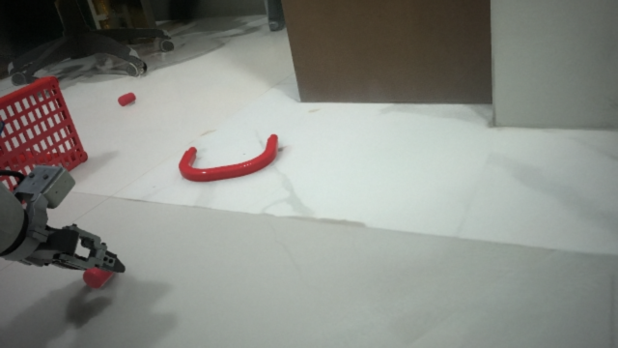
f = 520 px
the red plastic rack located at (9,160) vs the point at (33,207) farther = red plastic rack located at (9,160)
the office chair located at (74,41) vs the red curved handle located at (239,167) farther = office chair
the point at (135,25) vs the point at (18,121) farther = point at (135,25)
